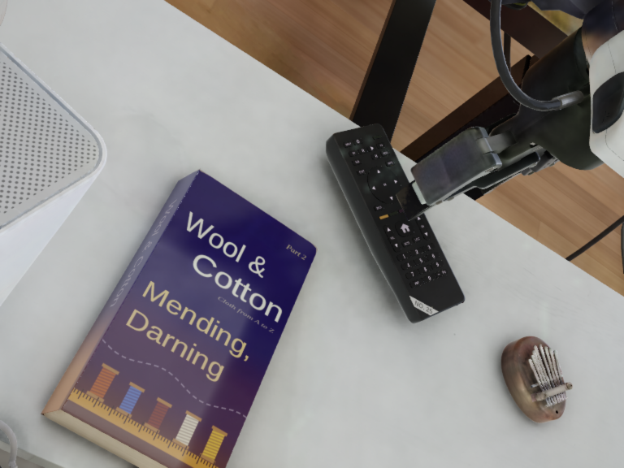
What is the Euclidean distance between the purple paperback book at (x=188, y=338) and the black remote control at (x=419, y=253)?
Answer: 8.3 inches
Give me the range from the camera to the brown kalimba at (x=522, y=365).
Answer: 26.0 inches
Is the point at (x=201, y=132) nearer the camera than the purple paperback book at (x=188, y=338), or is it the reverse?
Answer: the purple paperback book at (x=188, y=338)
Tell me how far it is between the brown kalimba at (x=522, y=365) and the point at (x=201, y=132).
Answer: 12.6 inches
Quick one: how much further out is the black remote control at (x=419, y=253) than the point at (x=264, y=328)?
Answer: 3.8 inches
